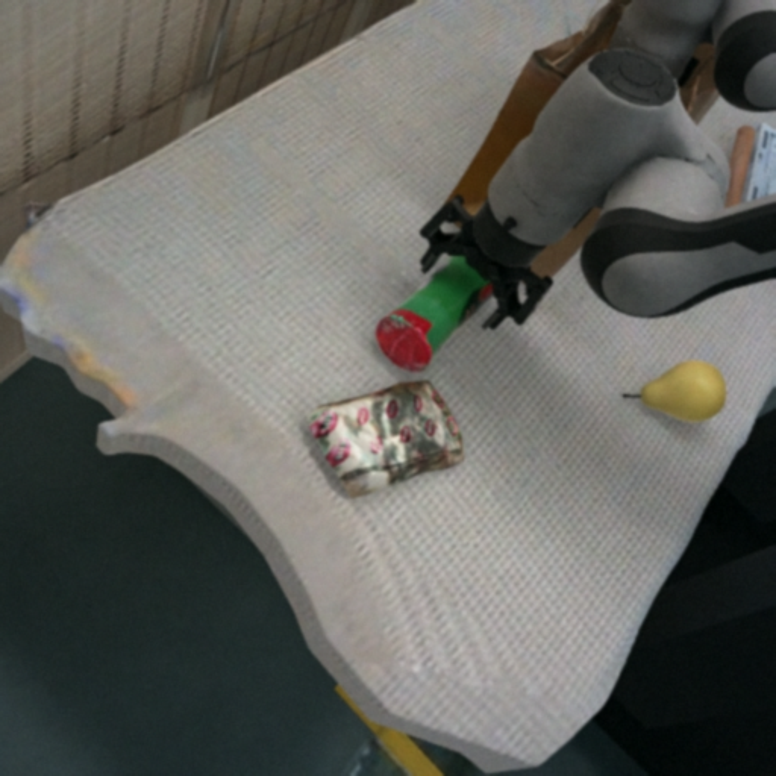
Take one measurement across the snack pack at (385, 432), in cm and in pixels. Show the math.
True size ≈ 9.5 cm
Endpoints: (372, 392), (402, 481)
Size in pixels = √((402 − 372)² + (481 − 392)²) = 94 px
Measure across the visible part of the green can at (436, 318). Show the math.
True size ≈ 6.2 cm
Endpoints: (412, 295), (454, 334)
Size in pixels = √((454 − 412)² + (334 − 295)²) = 57 px
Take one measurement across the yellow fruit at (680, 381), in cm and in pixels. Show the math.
True size ≈ 6.6 cm
Endpoints: (668, 413), (689, 361)
Size in pixels = √((689 − 668)² + (413 − 361)²) = 56 px
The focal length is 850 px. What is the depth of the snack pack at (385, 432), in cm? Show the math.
Depth = focal length × true size / size in pixels = 850 × 9.5 / 94 = 85.9 cm
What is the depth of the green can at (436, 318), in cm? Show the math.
Depth = focal length × true size / size in pixels = 850 × 6.2 / 57 = 92.5 cm
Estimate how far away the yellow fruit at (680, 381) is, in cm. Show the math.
Depth = focal length × true size / size in pixels = 850 × 6.6 / 56 = 100.2 cm
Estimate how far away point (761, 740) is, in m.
1.55
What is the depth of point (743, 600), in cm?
108.4
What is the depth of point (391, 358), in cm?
91.4
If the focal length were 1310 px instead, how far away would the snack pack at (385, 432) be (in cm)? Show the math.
Depth = focal length × true size / size in pixels = 1310 × 9.5 / 94 = 132.4 cm
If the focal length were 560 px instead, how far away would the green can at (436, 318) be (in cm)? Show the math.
Depth = focal length × true size / size in pixels = 560 × 6.2 / 57 = 60.9 cm
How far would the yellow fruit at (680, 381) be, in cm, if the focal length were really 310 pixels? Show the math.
Depth = focal length × true size / size in pixels = 310 × 6.6 / 56 = 36.5 cm
